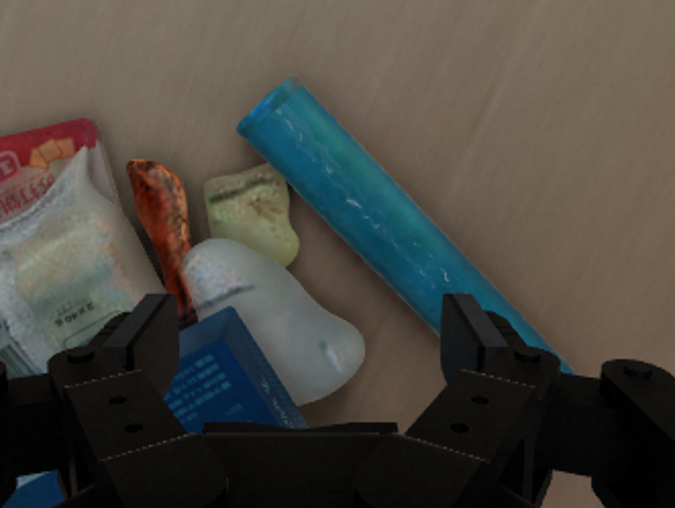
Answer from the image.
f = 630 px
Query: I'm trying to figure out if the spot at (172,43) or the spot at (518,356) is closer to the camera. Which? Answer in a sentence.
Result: In the depth comparison of the spot at (172,43) and the spot at (518,356), the closer one is the spot at (518,356).
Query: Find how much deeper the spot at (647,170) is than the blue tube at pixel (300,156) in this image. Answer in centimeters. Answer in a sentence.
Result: Relative to the blue tube at pixel (300,156), the spot at (647,170) is further back by 5.4 cm.
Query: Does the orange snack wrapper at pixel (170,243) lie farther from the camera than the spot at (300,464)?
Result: Yep.
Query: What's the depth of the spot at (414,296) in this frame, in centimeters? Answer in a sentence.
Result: The distance between the lens and the spot at (414,296) is 36.6 cm.
